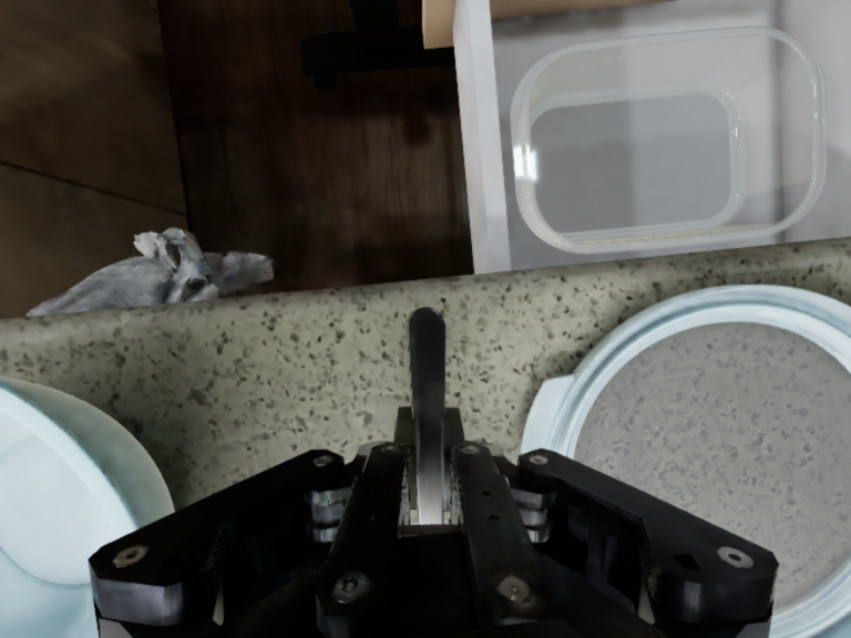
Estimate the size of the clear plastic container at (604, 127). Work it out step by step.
Physical size ≈ 19.4 cm
Edge pixels: (513, 154), (826, 125)
Size in pixels = √((826 − 513)² + (154 − 125)²) = 314 px
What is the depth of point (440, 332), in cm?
15.9
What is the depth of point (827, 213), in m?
0.31
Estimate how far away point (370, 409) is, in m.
0.22
